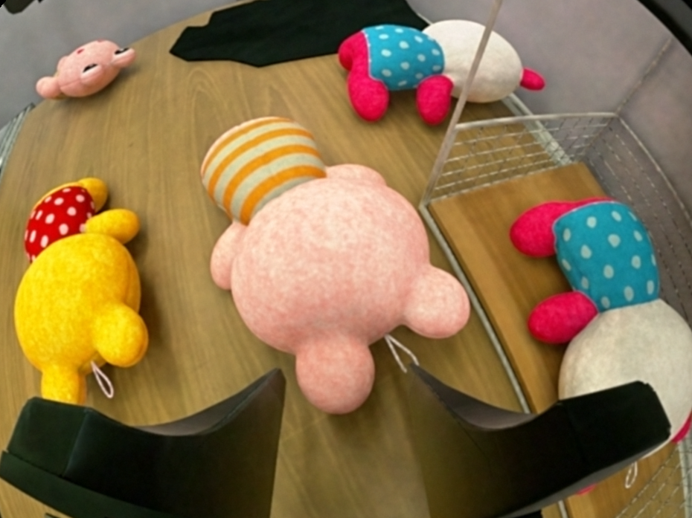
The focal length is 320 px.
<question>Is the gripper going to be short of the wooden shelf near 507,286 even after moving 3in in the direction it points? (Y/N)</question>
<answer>N</answer>
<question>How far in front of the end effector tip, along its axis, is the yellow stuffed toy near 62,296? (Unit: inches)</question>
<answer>About 0.6in</answer>
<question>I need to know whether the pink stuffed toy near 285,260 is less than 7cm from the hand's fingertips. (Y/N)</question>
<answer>Y</answer>
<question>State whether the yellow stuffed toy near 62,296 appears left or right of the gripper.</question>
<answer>Left</answer>
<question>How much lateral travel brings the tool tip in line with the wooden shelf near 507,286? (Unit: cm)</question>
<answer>Right by 10.9cm</answer>
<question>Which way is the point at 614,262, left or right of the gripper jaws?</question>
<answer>Right</answer>
